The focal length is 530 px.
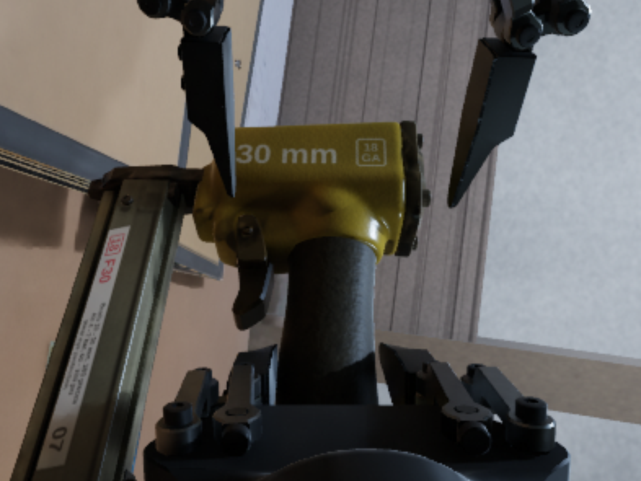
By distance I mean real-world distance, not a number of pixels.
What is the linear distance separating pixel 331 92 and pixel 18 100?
94.2 cm

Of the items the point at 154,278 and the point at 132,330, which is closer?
the point at 132,330

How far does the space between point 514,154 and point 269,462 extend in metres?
1.776

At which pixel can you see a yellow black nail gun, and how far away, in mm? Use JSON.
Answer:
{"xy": [105, 357], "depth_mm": 203}

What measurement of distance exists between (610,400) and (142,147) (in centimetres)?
97.7

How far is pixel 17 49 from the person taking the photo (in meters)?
0.237

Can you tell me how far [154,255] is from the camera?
0.774 ft

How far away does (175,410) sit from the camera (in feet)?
0.365

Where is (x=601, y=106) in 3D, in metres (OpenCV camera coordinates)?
(0.868, -0.412, 1.724)

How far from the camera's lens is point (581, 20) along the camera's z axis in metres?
0.160

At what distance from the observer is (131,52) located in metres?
0.334

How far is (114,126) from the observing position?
322mm

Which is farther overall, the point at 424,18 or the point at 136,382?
the point at 424,18

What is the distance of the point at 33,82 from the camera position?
0.249 m

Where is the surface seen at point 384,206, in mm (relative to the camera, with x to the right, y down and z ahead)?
(29, -15, 244)

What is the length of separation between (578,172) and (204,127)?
1747mm

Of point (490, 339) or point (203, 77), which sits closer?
point (203, 77)

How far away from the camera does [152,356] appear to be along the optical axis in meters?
0.220
